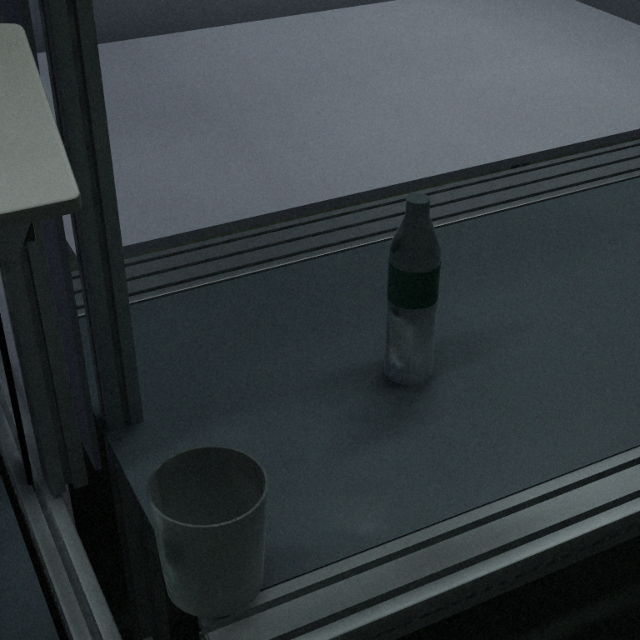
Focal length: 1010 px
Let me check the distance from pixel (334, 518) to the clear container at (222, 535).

about 14.6 centimeters

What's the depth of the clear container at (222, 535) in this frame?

about 63.7 centimeters

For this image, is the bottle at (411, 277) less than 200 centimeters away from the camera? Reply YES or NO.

YES

